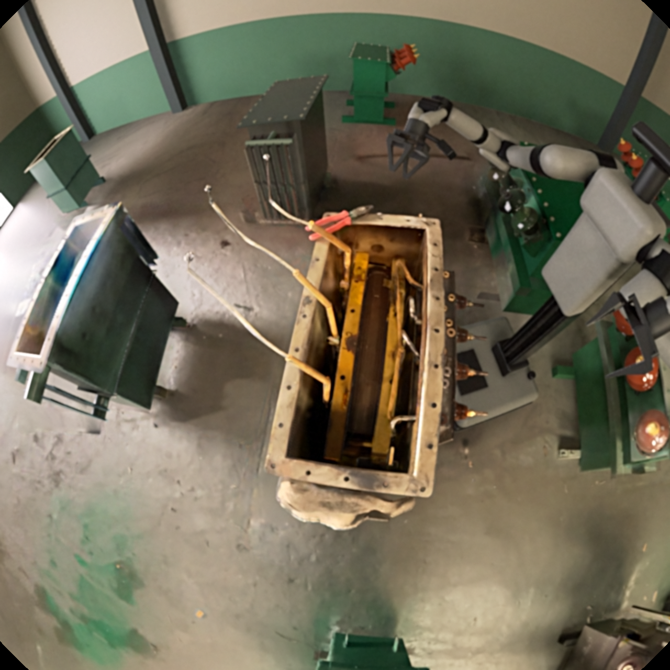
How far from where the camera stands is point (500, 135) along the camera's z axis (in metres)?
0.703

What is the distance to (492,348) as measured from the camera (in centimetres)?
137.3

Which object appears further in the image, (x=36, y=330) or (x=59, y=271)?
(x=59, y=271)

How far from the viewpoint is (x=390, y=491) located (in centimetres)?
58.2

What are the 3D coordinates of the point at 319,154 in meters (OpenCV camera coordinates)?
(-0.107, -1.211, 1.854)

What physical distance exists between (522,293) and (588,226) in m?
0.832

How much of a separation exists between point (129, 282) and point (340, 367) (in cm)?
112.3

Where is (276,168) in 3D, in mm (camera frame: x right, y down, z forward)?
(-303, -857, 1434)

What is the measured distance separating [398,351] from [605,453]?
1.269m

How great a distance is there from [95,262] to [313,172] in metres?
1.370

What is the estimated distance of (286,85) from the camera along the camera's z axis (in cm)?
153.5

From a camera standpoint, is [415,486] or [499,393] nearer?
[415,486]

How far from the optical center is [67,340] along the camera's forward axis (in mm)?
888

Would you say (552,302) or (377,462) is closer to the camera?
(377,462)

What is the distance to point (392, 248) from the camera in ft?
3.229

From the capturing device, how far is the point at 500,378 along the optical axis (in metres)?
1.331

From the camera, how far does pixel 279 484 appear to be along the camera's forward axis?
0.656 meters
